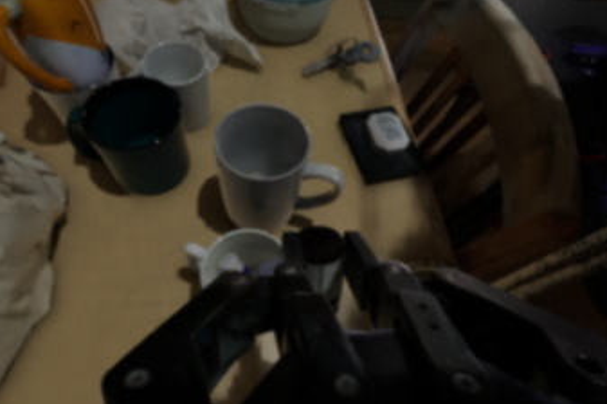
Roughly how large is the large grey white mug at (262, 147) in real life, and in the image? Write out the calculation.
Physical size ≈ 12.0 cm
Opposite edges: (243, 106), (293, 210)
Apparent size = √((293 − 243)² + (210 − 106)²) = 115 px
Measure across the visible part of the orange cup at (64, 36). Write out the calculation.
Physical size ≈ 10.3 cm
Opposite edges: (0, 53), (100, 28)
Apparent size = √((100 − 0)² + (53 − 28)²) = 103 px
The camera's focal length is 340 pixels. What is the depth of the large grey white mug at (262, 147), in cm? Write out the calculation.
Depth = focal length × physical size ÷ apparent size = 340 × 12.0 ÷ 115 = 35.5 cm
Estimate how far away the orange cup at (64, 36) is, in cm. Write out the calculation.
Depth = focal length × physical size ÷ apparent size = 340 × 10.3 ÷ 103 = 34.0 cm
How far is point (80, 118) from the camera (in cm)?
34.7
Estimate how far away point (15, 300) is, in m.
0.324
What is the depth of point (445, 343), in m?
0.084
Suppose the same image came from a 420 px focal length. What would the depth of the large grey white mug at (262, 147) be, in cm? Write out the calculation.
Depth = focal length × physical size ÷ apparent size = 420 × 12.0 ÷ 115 = 43.8 cm
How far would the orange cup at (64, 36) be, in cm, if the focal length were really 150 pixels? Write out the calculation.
Depth = focal length × physical size ÷ apparent size = 150 × 10.3 ÷ 103 = 15.0 cm
